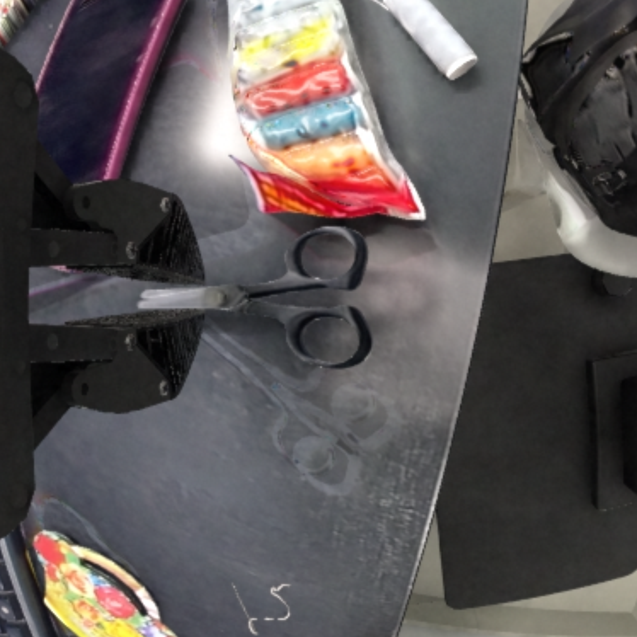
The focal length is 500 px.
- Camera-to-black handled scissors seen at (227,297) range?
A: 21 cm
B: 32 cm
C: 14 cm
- A
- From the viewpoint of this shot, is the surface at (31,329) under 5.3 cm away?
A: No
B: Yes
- A
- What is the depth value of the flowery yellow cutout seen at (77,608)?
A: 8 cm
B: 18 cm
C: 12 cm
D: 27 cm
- D
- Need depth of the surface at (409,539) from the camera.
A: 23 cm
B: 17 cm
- A
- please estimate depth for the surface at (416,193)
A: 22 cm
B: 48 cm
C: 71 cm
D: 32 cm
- A
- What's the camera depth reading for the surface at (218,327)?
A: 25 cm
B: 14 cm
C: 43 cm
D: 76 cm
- A
